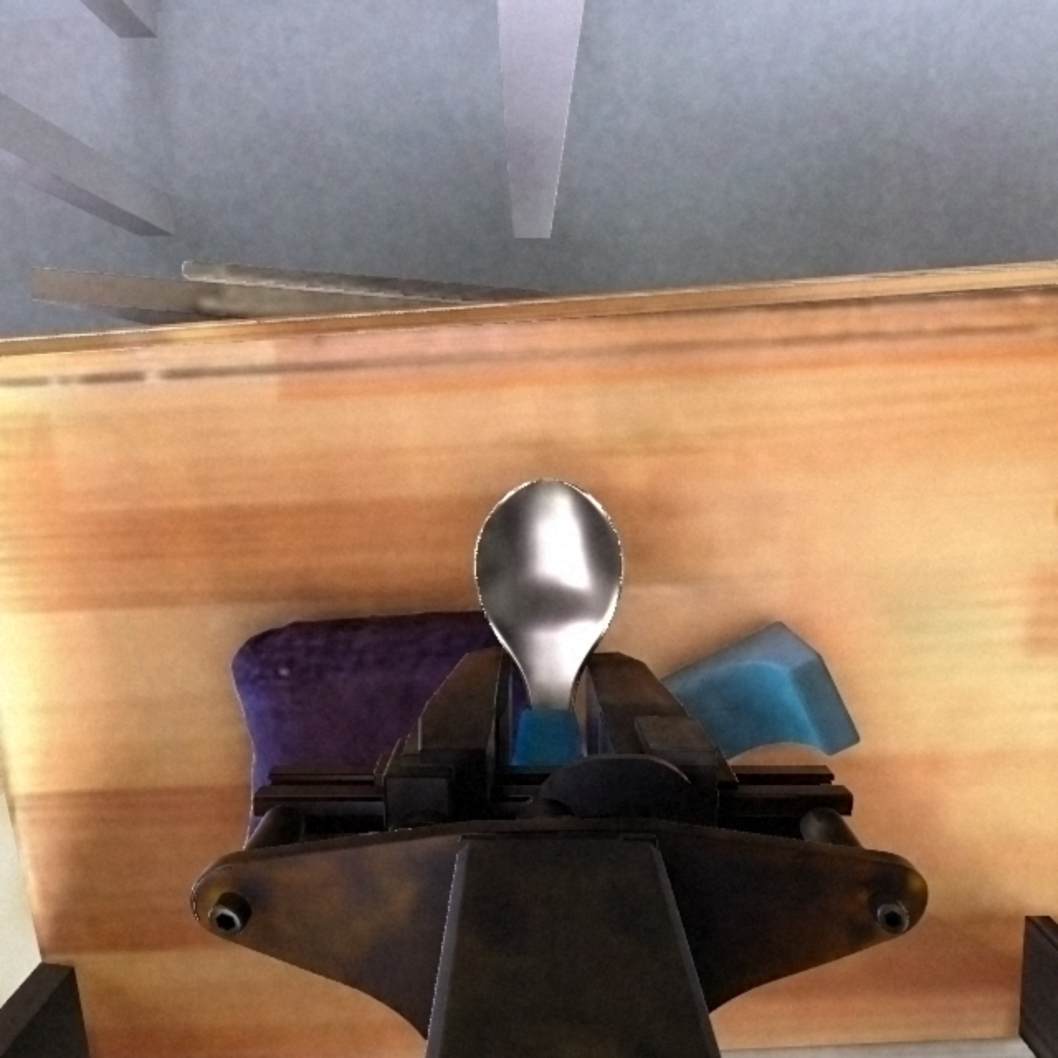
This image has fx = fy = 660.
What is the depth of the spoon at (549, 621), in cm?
14.1
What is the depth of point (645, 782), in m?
0.099
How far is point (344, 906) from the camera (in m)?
0.092
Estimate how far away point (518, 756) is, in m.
0.149
